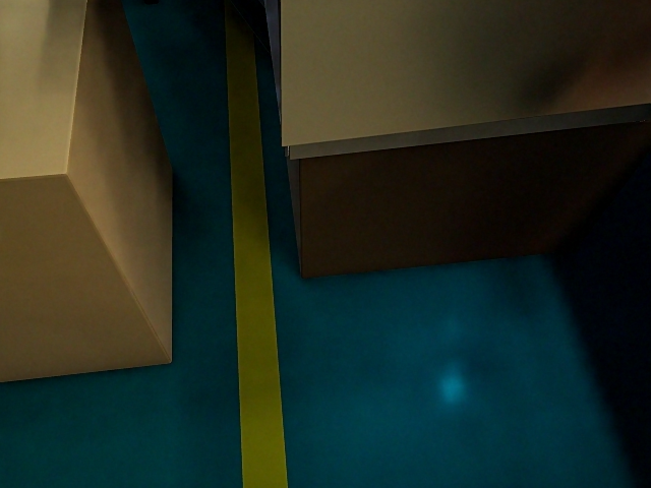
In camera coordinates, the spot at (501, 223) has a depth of 81.9 centimetres.
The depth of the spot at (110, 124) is 59.8 centimetres.
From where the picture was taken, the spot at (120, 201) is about 60.9 centimetres away.
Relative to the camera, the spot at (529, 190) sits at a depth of 75.8 centimetres.
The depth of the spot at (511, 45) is 47.7 centimetres.
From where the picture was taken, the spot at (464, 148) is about 66.8 centimetres away.
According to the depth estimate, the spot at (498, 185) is 73.9 centimetres from the camera.
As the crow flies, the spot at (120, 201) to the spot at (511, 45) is 40.1 centimetres.
